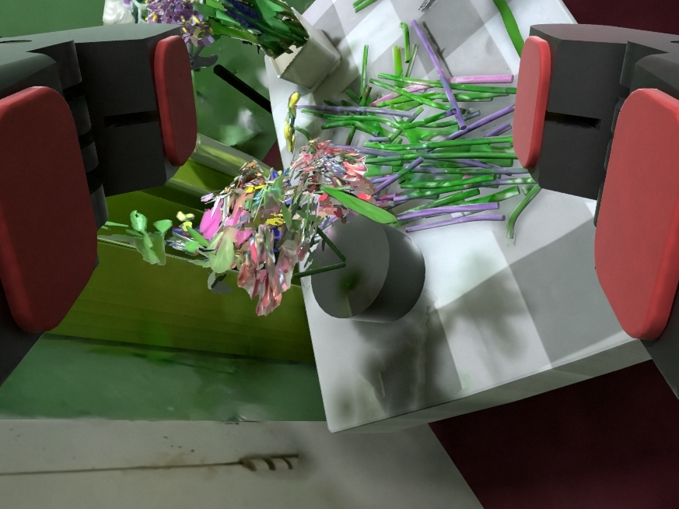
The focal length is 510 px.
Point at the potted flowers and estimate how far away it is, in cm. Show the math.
Position in the image: (349, 258)
Endpoints: (246, 161), (334, 317)
Size in the image = √((334 - 246)² + (317 - 161)²) = 179 px
True size ≈ 16.3 cm
Distance = focal length · true size / size in the image = 510 · 16.3 / 179 = 46.4 cm
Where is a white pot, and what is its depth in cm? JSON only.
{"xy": [298, 50], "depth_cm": 68.8}
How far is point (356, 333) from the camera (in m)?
0.526
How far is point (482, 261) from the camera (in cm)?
45.4
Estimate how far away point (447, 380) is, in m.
0.441
